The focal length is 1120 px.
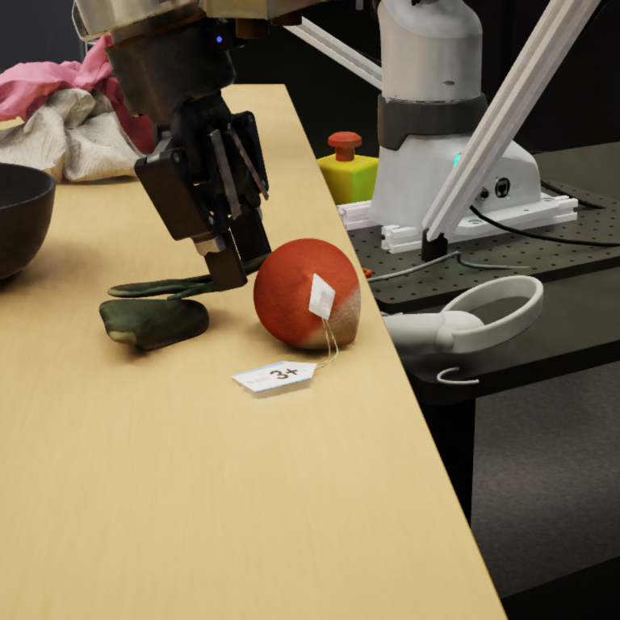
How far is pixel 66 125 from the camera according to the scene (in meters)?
1.141

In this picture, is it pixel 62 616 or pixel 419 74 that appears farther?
pixel 419 74

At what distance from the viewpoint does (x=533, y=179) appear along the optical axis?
1.283 m

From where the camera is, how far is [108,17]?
68.1cm

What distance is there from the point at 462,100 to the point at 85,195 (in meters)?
0.417

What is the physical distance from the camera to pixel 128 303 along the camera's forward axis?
74.6 centimetres

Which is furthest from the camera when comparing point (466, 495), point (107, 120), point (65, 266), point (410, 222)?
point (466, 495)

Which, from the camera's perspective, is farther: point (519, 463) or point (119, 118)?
point (519, 463)

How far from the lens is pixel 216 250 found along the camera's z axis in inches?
28.32

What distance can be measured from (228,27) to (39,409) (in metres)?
0.260

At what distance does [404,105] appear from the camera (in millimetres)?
1206

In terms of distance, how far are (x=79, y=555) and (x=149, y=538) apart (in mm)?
33

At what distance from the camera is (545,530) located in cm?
236.2

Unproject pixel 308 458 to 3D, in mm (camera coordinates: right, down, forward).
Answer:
(-1, 79, 590)

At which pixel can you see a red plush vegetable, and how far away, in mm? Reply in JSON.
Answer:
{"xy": [307, 272], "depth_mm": 706}

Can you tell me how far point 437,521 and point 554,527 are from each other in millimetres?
1931

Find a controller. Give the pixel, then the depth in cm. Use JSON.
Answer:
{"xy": [465, 337], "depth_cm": 92.6}

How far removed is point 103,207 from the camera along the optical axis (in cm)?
105.4

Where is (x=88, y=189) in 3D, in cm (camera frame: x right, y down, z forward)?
(-22.2, -12.1, 111.6)
